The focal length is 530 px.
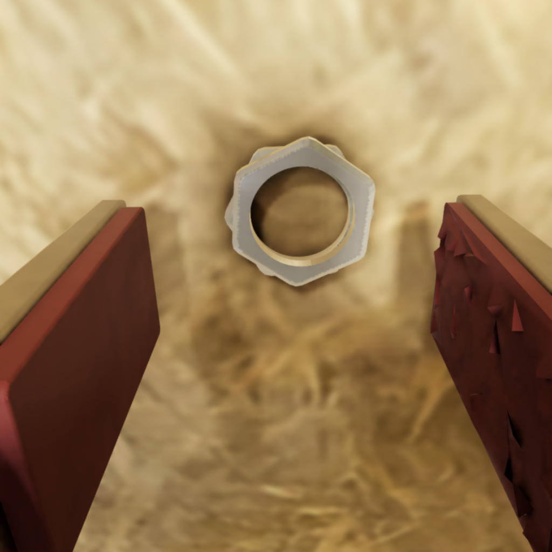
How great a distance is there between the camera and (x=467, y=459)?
134 millimetres

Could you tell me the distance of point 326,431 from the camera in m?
0.130

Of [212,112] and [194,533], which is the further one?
[194,533]

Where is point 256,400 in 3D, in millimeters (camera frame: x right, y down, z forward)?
(-5, 30, 126)

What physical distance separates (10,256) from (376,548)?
0.121m

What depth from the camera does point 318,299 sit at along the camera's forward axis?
4.51 inches

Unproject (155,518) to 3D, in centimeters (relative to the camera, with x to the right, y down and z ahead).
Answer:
(-3.2, 6.6, 14.4)

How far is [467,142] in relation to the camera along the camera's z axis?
10.0 centimetres

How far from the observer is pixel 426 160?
102 mm

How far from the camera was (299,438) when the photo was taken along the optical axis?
0.131 metres

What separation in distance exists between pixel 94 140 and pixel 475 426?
81mm

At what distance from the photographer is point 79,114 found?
0.099m

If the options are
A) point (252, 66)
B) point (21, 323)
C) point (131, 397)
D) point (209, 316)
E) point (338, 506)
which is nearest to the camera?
point (21, 323)

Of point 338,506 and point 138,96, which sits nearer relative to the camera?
point 138,96

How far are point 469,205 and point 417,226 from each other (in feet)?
0.116

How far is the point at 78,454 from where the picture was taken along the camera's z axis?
2.04 inches

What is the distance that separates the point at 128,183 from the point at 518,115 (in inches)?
2.93
